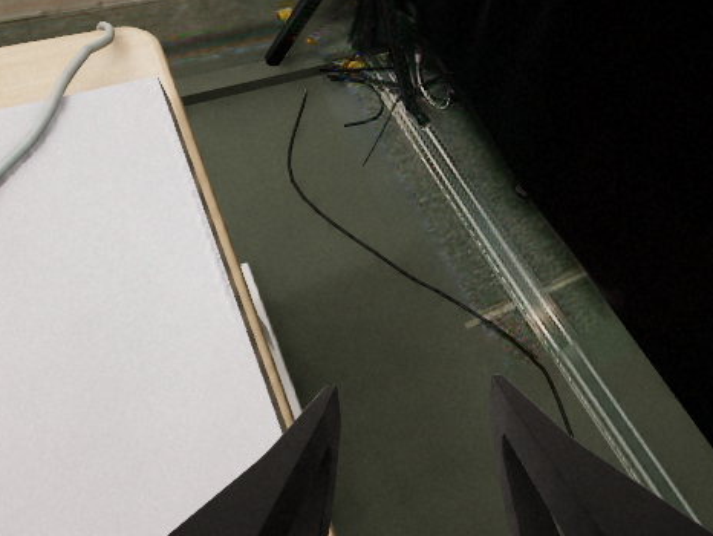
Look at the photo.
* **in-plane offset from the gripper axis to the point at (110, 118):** 0.235 m left / 0.042 m up
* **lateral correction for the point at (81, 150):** left
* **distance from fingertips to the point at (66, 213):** 0.304 m
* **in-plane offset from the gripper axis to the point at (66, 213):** 0.239 m left / 0.013 m down
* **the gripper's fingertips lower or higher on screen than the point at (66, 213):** lower
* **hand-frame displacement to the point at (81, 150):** 0.246 m left / 0.022 m up / 0.230 m forward
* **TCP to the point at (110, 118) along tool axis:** 0.257 m
